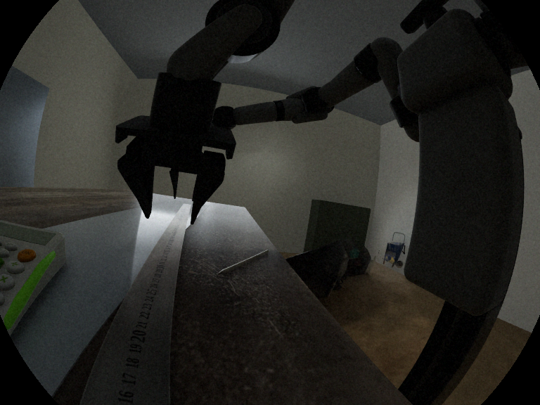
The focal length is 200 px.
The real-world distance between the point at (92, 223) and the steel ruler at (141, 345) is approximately 29 centimetres.
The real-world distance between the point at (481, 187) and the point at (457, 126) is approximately 9 centimetres.
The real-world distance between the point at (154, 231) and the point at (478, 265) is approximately 45 centimetres.
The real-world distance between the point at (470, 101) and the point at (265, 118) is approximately 49 centimetres.
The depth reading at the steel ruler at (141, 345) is 7 centimetres.
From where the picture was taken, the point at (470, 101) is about 14 centimetres away.
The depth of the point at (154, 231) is 29 centimetres.
